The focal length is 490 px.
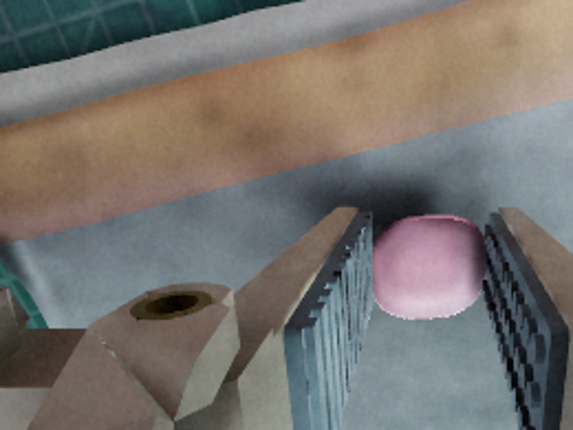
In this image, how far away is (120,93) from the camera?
124 millimetres

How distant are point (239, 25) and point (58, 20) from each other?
0.04 metres

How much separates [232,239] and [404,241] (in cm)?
4.9

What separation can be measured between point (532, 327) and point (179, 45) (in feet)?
0.32

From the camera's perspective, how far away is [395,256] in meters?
0.10

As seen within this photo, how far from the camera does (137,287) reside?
139mm

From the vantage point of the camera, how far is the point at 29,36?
0.443ft

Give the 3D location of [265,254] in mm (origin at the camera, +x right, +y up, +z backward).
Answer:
(-3, -11, -128)

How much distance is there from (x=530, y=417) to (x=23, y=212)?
0.12 m

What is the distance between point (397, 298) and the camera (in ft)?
0.32

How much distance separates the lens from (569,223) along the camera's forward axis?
0.345 feet

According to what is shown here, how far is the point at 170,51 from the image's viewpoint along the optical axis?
4.68 inches

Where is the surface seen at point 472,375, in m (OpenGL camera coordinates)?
(0.050, -0.044, -0.119)

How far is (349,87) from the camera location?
11.3 cm

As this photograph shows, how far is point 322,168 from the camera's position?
0.391 feet

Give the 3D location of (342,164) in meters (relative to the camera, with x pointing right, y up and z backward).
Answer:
(0.015, 0.011, -0.118)
